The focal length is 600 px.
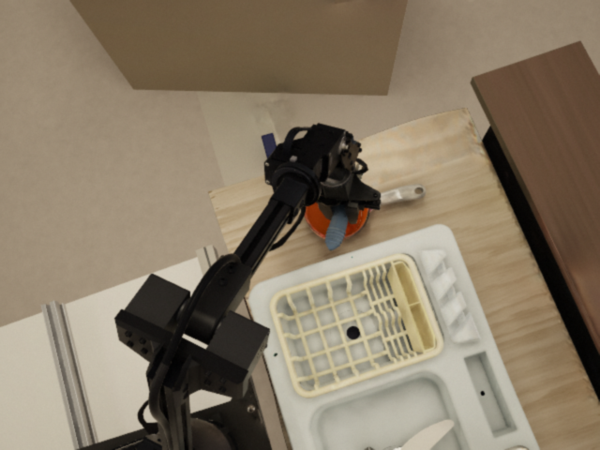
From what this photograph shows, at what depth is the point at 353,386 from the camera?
2.342ft

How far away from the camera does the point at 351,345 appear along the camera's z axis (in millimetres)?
778

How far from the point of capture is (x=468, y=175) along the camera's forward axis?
2.814ft

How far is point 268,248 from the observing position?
522 millimetres

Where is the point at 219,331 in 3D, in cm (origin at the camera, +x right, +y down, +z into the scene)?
(-5.9, 7.8, 44.0)

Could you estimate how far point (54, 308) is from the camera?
32.35 inches

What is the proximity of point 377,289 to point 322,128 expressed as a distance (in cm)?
26.9

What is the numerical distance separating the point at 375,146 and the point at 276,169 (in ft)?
1.09

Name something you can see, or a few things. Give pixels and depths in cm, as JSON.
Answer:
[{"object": "yellow dish rack", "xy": [417, 298], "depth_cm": 73.2}, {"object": "orange pot", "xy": [396, 195], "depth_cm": 82.4}, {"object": "blue handled utensil", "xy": [335, 236], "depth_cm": 74.0}]

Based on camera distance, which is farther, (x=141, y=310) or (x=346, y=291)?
(x=346, y=291)

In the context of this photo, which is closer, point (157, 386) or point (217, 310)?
point (157, 386)

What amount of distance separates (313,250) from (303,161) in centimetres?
28.8

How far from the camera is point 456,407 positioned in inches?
27.56

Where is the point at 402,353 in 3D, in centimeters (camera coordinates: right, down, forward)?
(12.8, 16.1, 74.8)

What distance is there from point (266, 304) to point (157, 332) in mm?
322

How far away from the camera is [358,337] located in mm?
808

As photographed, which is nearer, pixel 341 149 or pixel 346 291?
pixel 341 149

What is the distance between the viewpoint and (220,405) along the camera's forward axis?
77.3 cm
